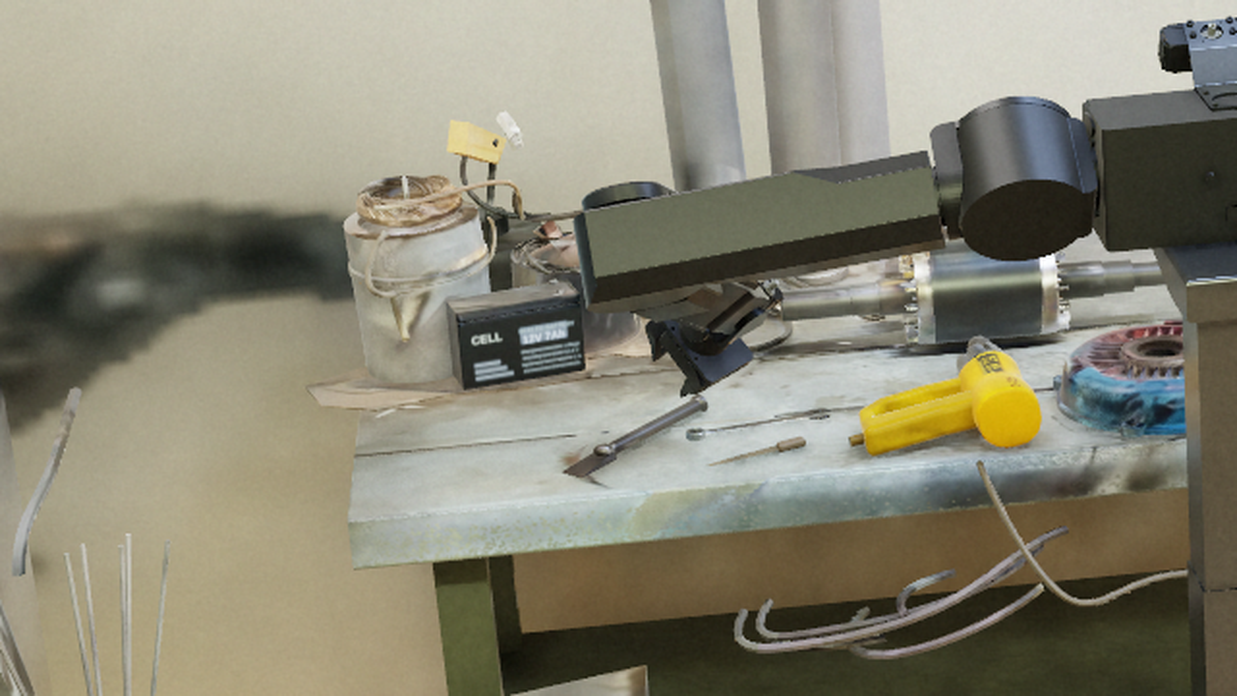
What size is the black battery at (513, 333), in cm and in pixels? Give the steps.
Physical size ≈ 15.6 cm
Endpoints: (450, 344), (581, 322)
Size in the image = √((581 − 450)² + (344 − 322)²) = 133 px
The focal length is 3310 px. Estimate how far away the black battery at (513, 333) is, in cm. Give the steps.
Distance = focal length × physical size / size in the image = 3310 × 15.6 / 133 = 388.2 cm
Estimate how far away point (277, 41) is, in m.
4.476
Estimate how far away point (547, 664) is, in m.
4.501
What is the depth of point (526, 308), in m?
3.884
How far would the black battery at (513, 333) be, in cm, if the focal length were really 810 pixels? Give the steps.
Distance = focal length × physical size / size in the image = 810 × 15.6 / 133 = 95.0 cm
